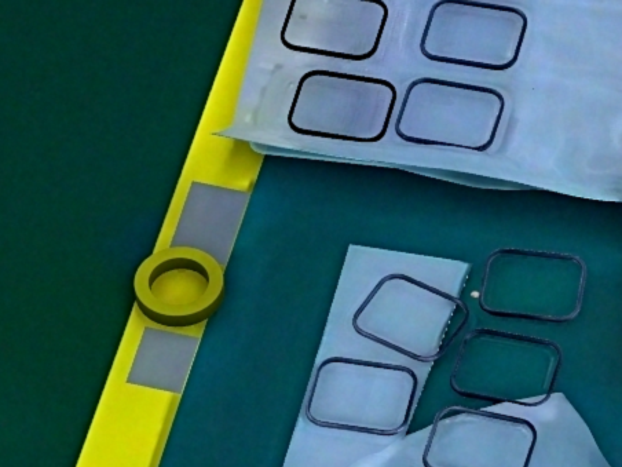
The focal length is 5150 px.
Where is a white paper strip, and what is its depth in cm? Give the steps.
Pixel: (359, 270)
Edges: (312, 368), (418, 400)
Span in pixels = √((418 - 312)² + (400 - 368)²) = 111 px
Actual span ≈ 4.7 cm
Distance = focal length × actual span / span in pixels = 5150 × 4.7 / 111 = 218.1 cm
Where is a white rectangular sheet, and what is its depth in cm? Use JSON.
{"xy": [593, 80], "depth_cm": 224.5}
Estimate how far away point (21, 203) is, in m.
2.220
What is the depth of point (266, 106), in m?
2.234
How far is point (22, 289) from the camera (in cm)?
219.1
